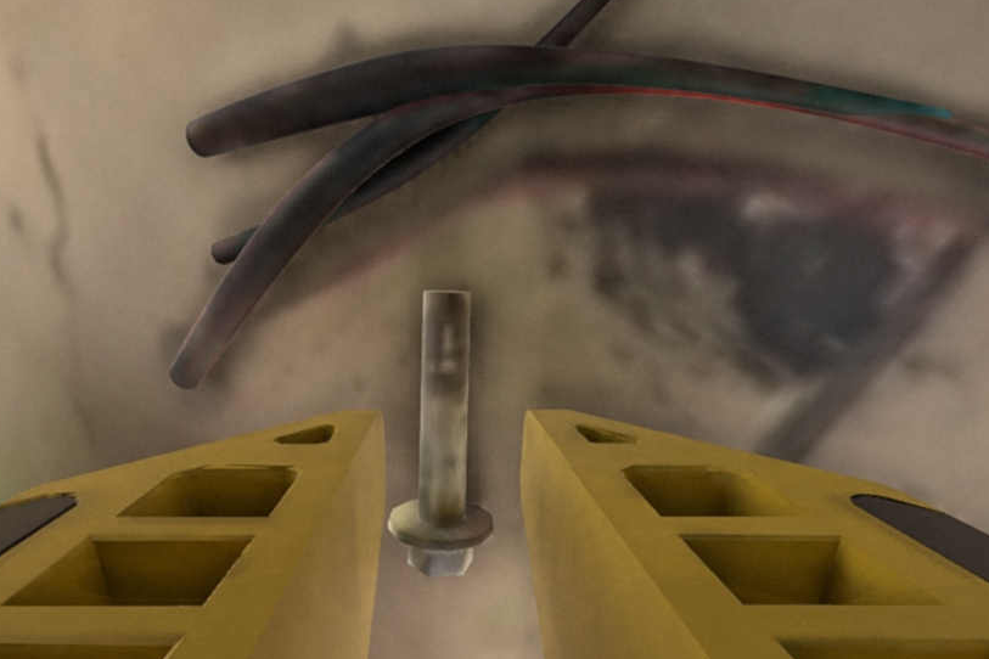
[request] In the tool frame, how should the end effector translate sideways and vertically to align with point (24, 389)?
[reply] Left: 88 millimeters and down: 21 millimeters.
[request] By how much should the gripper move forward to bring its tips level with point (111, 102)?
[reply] 48 millimeters.
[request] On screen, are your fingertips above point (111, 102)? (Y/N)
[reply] N.
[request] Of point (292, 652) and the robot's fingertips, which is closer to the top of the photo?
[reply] The robot's fingertips.
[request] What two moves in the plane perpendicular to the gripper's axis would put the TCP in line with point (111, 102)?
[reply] Left: 60 millimeters and up: 37 millimeters.
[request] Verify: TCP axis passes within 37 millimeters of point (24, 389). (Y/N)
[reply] N.
